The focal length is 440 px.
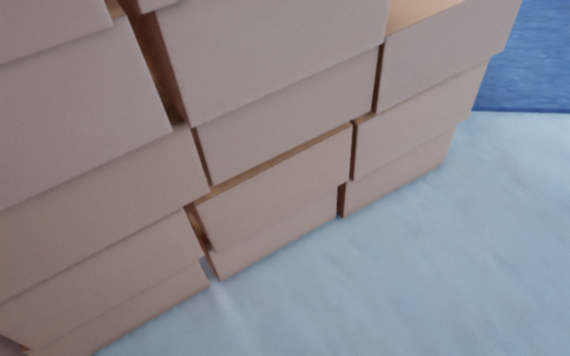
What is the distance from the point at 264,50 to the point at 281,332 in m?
0.449

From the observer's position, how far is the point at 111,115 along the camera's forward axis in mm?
372

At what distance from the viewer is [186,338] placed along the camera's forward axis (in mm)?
683

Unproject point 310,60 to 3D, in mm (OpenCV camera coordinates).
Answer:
(26, -120, 451)

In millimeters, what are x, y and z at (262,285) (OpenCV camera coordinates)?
(-38, 178, 730)

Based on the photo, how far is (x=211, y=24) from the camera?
1.186 feet

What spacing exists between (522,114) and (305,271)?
0.587 meters

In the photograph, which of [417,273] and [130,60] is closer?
[130,60]

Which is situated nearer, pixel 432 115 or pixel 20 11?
pixel 20 11

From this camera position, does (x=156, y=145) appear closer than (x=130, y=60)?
No

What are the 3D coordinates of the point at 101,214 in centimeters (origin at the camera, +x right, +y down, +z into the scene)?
(-19.1, 3.8, 46.0)

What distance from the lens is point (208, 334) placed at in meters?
0.685

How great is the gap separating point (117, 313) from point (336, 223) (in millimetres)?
387

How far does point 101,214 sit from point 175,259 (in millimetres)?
171

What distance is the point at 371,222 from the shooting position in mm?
792

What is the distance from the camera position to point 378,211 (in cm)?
80.7

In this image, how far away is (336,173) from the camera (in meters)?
0.660

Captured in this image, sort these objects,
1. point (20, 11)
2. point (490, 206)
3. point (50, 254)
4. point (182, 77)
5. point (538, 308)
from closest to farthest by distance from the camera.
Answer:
point (20, 11) < point (182, 77) < point (50, 254) < point (538, 308) < point (490, 206)

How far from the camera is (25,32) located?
29.0 cm

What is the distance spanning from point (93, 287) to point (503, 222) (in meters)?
0.667

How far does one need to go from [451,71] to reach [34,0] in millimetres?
525

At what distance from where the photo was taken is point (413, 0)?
544mm

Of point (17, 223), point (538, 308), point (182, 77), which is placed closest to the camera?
point (182, 77)
